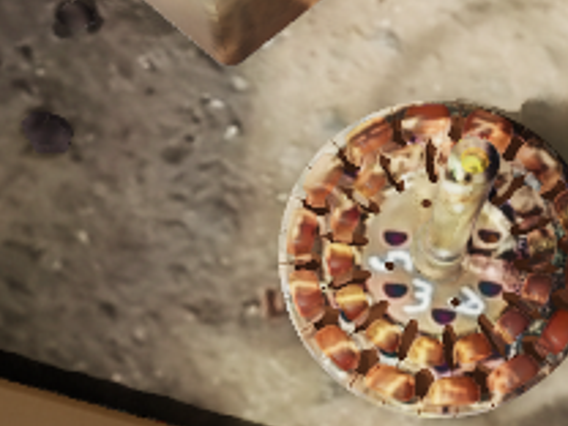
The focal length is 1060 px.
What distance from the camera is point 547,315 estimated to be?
42.4cm

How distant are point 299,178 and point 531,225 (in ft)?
0.327

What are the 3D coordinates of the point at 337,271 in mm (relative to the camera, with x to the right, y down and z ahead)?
(22, 24, 429)

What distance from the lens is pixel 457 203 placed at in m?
0.348

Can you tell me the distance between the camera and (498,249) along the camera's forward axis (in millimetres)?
434

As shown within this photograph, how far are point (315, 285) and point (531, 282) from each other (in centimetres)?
8.7

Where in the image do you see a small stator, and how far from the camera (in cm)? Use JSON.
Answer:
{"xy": [383, 277], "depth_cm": 43.2}

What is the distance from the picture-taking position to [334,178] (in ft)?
1.443

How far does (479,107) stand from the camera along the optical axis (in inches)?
17.82

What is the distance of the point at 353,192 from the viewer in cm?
44.9

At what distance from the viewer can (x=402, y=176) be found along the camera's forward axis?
0.445 meters

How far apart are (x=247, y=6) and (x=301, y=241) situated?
9.6cm

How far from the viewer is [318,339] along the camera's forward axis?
42.1 centimetres

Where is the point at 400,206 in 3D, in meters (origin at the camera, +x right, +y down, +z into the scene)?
(0.048, -0.003, 0.441)

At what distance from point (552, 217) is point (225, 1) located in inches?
6.19
